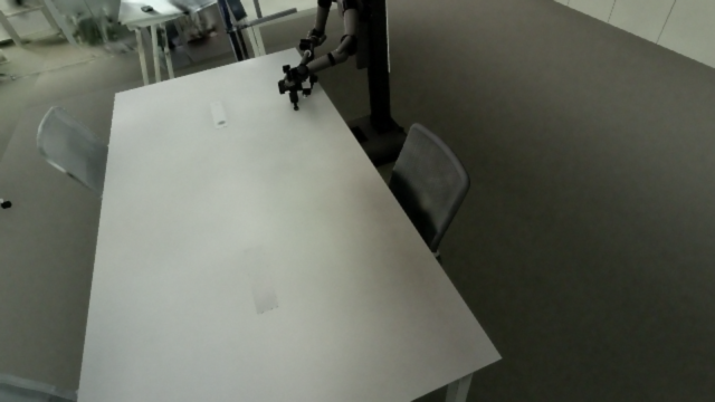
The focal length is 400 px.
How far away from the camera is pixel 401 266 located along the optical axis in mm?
1432

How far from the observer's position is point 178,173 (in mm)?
1936

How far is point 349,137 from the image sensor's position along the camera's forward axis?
2.011 metres

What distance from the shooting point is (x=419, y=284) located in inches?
54.06

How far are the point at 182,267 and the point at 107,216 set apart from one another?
1.761 feet

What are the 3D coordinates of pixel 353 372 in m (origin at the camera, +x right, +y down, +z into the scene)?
(-0.012, 0.508, 1.182)

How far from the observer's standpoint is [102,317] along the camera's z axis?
1.398m

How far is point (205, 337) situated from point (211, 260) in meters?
0.321

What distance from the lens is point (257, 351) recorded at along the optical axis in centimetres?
125.7

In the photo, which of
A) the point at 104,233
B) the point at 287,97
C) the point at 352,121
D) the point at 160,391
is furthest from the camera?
the point at 352,121

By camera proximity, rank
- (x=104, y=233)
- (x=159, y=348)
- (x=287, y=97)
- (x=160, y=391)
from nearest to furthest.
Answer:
(x=160, y=391), (x=159, y=348), (x=104, y=233), (x=287, y=97)

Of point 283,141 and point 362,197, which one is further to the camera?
point 283,141

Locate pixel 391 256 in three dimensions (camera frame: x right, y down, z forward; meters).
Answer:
(0.125, 0.204, 1.468)

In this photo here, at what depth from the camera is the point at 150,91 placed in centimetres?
257.6

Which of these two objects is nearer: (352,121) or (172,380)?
(172,380)

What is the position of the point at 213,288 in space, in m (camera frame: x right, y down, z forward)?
(-0.519, 0.317, 1.440)

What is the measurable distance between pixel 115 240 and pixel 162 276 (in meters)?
0.334

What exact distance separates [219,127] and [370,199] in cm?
103.1

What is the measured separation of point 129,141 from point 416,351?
74.62 inches

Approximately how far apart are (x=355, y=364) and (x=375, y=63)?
6.346 ft

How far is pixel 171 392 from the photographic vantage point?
1.190 metres

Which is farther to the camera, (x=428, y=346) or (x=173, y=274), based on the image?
(x=173, y=274)

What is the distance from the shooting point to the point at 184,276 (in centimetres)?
149.2
